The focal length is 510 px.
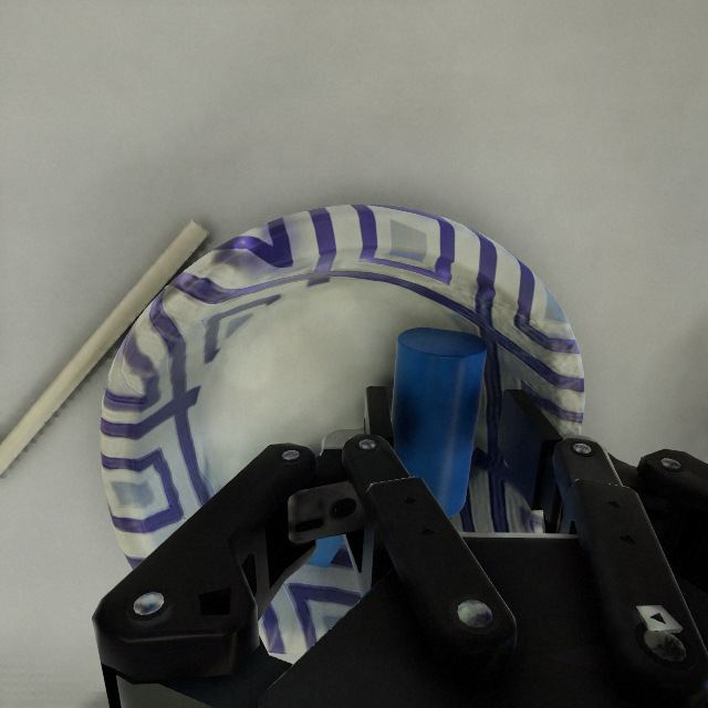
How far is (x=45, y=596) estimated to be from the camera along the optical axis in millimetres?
187

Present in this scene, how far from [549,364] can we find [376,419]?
0.188 ft

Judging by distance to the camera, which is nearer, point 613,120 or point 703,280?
point 613,120

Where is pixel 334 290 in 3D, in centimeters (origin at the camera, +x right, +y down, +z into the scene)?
(-0.6, -2.0, 16.2)

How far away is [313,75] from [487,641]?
144 mm

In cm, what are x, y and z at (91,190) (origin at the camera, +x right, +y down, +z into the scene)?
(-7.4, -4.6, 14.3)

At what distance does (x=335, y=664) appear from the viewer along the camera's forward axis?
7.2 cm

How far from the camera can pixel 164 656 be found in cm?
7.2

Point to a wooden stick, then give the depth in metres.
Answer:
[142, 295], 0.151 metres

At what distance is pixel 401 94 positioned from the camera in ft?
0.50

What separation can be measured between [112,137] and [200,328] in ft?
0.20

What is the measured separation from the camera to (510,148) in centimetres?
16.5

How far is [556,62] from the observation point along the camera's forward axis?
158 mm

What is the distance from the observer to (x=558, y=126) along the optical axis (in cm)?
16.6

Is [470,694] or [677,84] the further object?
[677,84]

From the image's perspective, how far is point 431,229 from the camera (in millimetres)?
129

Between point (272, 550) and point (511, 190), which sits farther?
point (511, 190)

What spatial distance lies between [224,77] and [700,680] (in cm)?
16.1
